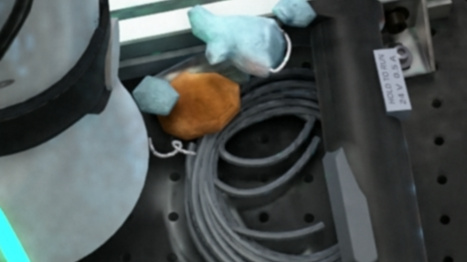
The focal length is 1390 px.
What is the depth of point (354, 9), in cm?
76.7
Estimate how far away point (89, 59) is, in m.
0.619
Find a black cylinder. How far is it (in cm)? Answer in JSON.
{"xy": [375, 98], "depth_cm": 74.6}
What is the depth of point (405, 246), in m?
0.714
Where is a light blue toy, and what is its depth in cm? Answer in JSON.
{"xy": [233, 53], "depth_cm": 75.8}
